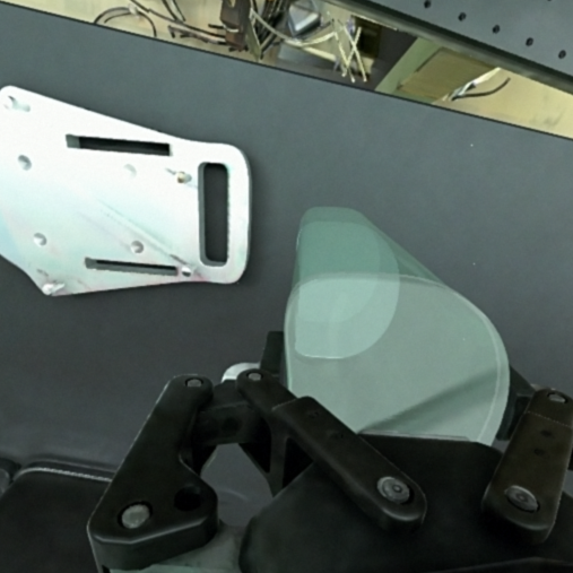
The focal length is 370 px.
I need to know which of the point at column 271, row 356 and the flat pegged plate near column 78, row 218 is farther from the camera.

It would be the flat pegged plate near column 78, row 218.

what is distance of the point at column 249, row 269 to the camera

I'd estimate 0.412 meters.

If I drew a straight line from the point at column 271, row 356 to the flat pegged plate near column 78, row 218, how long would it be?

Around 0.332 meters, point to point.

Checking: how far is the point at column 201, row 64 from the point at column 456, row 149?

It comes to 0.242 meters.

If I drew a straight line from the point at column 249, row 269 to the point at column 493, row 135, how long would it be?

0.263 meters or so.

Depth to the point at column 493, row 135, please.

0.367 meters from the camera.

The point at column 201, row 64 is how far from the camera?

Approximately 0.365 meters.

